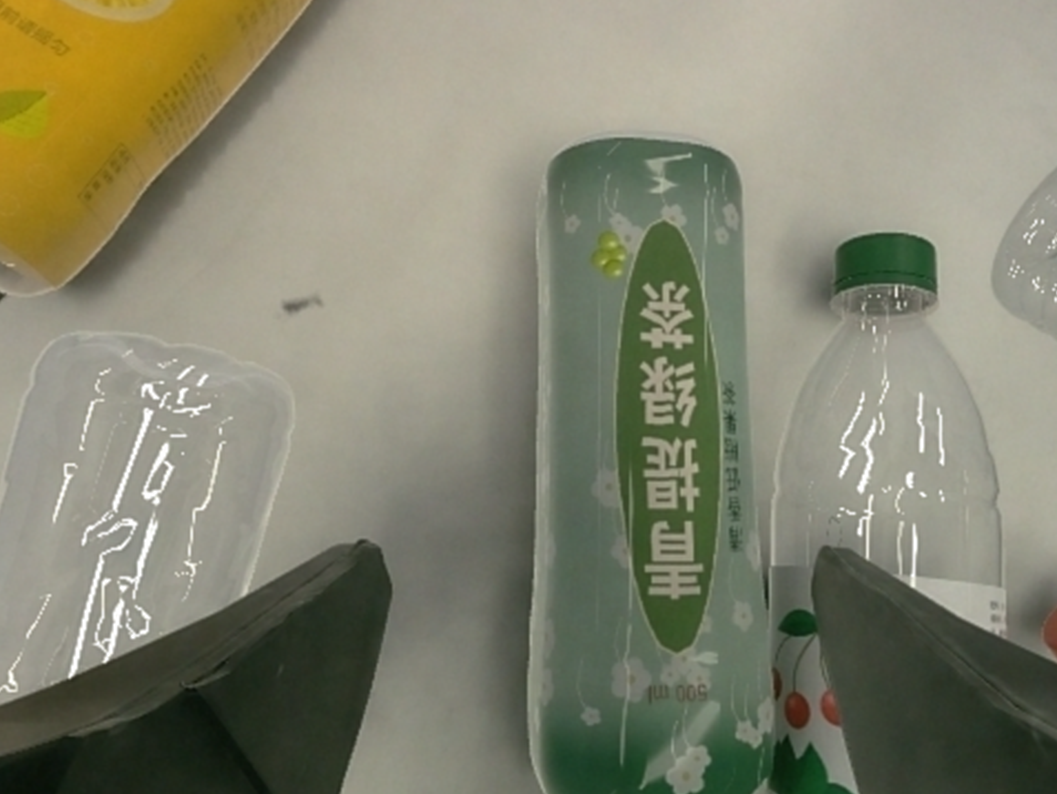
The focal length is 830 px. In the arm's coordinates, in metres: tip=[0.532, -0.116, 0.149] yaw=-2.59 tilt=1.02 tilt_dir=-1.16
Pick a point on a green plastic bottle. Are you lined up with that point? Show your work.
Green plastic bottle: at (612, 684)
Going straight down, the gripper lands at: (527, 547)
Gap right in the picture ≈ 0.014 m
Gap up in the picture ≈ -0.032 m
Picture right, in the arm's axes = (cos(yaw), sin(yaw)) = (cos(-2.59), sin(-2.59)) = (-0.852, -0.524)
Picture up, in the arm's axes = (-sin(yaw), cos(yaw)) = (0.524, -0.852)
Move = gap right · picture right + gap up · picture up = 0.014 · (-0.852, -0.524) + (-0.032) · (0.524, -0.852) = (-0.029, 0.020) m
Goal = tip + move = (0.532, -0.116) + (-0.029, 0.020) = (0.503, -0.096) m
Distance to move = √((-0.029)² + 0.020²) = 0.035 m
Lined up (within 0.02 m)? 0.035 ≥ 0.02, so no
